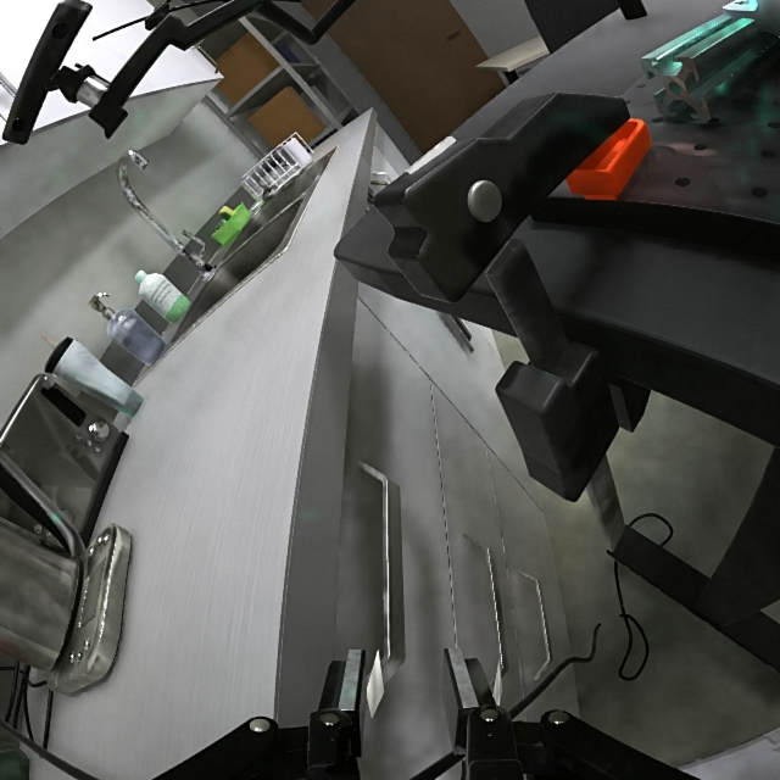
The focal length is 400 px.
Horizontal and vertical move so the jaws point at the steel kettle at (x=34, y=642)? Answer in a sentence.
Move 329 millimeters left and 119 millimeters down to align with the steel kettle at (x=34, y=642).
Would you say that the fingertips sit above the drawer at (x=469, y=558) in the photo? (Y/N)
N.
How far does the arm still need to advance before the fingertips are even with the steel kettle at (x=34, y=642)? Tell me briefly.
93 millimeters from the fingertips.
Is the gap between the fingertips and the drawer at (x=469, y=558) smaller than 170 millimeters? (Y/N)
N
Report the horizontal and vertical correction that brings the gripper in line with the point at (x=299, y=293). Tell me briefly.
Approximately 97 millimeters left and 222 millimeters up.
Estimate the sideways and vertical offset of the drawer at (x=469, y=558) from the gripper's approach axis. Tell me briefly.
The gripper should go 85 millimeters right and 65 millimeters down.
